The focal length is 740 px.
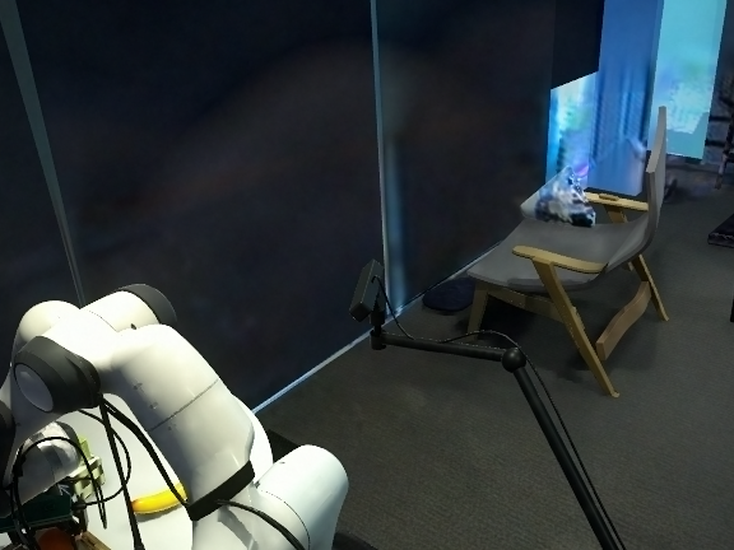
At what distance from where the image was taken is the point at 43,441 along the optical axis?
1.200 metres

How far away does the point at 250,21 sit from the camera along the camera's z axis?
99.58 inches

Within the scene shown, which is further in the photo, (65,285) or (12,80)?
(65,285)

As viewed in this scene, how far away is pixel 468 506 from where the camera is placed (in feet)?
8.296

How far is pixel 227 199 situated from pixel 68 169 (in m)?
0.622

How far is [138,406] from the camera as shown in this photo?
34.97 inches

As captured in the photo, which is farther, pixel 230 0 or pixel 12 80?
pixel 230 0

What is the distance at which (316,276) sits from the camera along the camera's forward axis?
10.372 feet

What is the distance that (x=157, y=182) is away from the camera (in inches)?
94.85

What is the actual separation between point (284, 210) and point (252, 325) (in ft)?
1.546

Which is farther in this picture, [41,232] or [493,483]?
[493,483]

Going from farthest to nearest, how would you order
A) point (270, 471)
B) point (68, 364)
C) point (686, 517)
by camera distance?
1. point (686, 517)
2. point (270, 471)
3. point (68, 364)

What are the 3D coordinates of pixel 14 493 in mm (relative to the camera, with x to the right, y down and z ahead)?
(-539, 334, 1135)

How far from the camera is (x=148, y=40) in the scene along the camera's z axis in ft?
7.379

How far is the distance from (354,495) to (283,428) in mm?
488

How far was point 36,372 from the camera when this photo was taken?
88.5 cm

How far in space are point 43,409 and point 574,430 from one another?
7.590 ft

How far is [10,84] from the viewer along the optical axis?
1979 mm

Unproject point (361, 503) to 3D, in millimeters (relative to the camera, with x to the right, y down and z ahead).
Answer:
(-20, 794, 2567)

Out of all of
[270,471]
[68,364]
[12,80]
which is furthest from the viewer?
[12,80]

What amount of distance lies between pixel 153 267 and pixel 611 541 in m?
1.792

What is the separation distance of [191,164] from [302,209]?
59.7cm

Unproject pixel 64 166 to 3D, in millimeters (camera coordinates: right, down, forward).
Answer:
(-875, -315, 2147)
